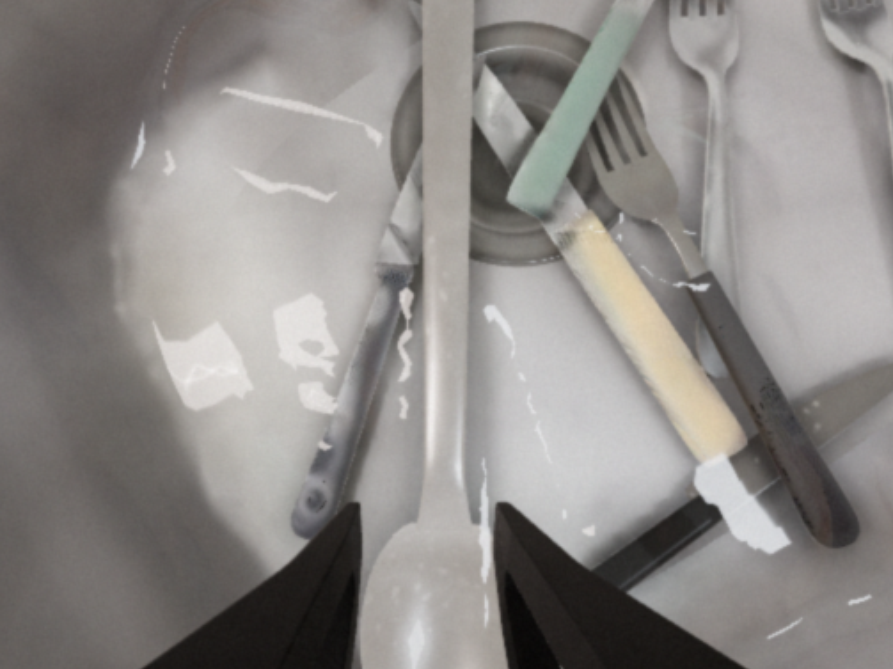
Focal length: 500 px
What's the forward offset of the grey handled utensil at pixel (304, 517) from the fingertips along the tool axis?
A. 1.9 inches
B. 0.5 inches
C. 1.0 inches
A.
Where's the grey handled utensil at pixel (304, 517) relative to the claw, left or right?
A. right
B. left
B.
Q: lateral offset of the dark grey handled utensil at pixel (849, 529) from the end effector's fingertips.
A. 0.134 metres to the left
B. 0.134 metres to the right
B.
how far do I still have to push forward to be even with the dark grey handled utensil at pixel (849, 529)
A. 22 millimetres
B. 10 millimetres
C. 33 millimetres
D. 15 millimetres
C.
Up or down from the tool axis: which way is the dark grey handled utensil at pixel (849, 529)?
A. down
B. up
A.
